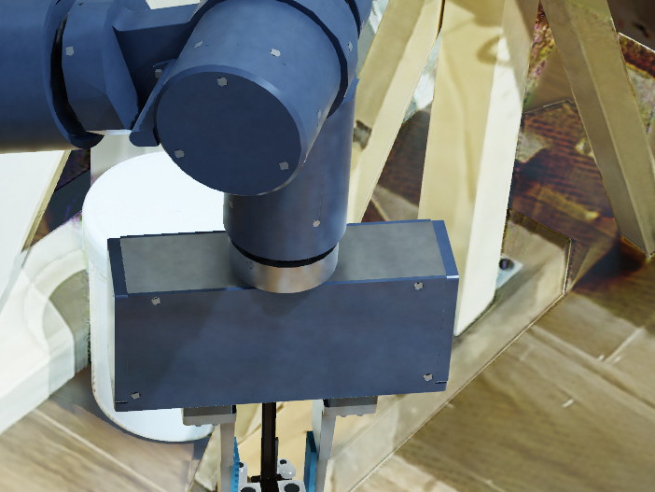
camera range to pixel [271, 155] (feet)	3.7
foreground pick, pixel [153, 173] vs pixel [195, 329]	pixel [195, 329]
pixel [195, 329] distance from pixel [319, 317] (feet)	0.2
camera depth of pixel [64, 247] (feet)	6.2
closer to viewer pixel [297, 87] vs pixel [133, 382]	pixel [297, 87]
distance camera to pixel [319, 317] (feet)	4.3
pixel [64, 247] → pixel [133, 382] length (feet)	1.9
